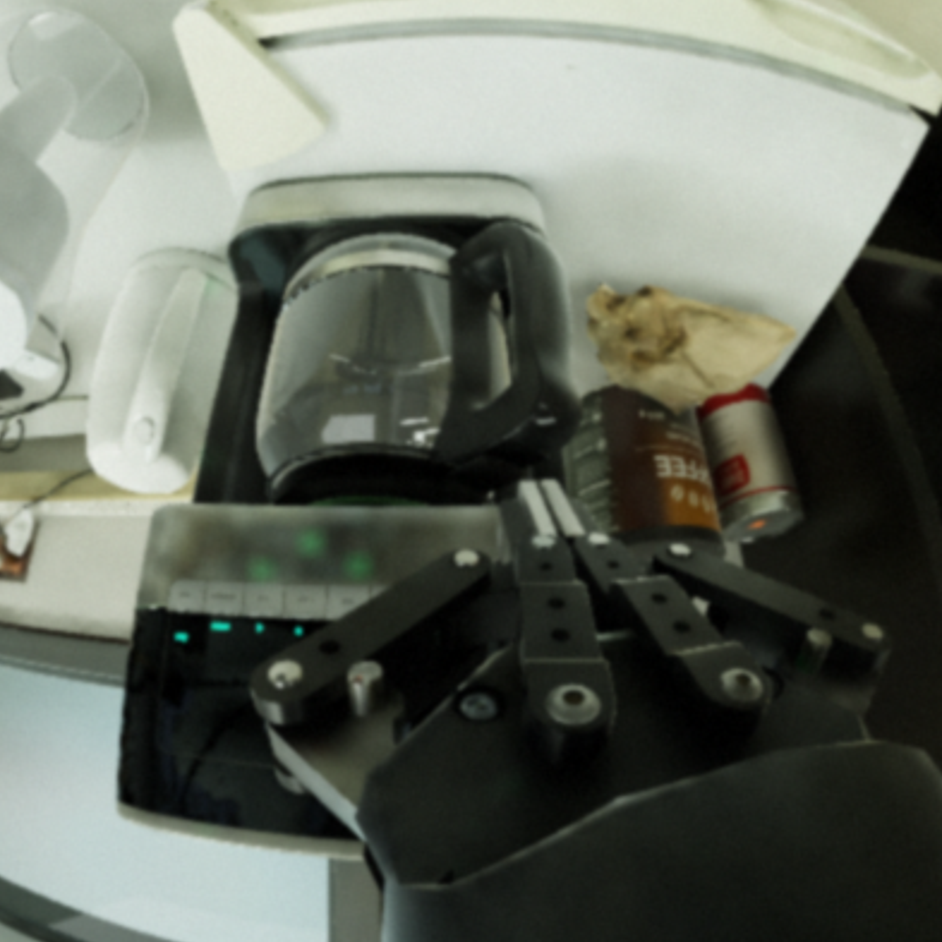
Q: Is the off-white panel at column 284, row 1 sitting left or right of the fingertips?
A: Confirmed: left.
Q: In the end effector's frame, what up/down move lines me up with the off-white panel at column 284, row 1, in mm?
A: The gripper should go 234mm up.
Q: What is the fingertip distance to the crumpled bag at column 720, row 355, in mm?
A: Around 303mm to the crumpled bag at column 720, row 355.
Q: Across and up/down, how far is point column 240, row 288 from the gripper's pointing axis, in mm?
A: The gripper should go 160mm to the left and 61mm up.
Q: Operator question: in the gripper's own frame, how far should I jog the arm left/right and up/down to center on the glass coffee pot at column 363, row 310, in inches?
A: You'd move 2.6in to the left and 2.0in up.
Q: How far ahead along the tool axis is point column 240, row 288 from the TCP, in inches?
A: 8.3in along the approach axis.
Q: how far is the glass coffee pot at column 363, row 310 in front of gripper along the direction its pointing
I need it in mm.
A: It's 129mm.
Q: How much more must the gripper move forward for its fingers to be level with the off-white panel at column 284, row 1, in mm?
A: It's 151mm.
